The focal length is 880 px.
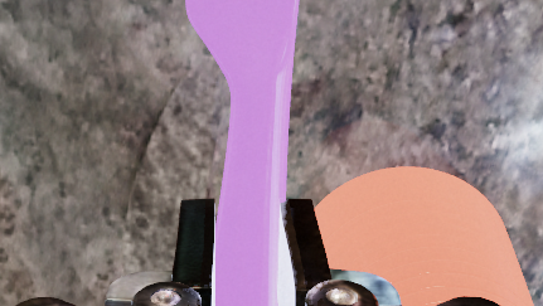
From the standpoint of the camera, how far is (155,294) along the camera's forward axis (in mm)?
144

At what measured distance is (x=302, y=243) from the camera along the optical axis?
0.545 feet

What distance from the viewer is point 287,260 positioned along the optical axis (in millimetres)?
167

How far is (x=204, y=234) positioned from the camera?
16.8 cm

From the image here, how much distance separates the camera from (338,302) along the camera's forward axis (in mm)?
142

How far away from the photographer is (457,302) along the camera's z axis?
14.4 centimetres

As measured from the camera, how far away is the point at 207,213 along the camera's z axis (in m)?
0.176
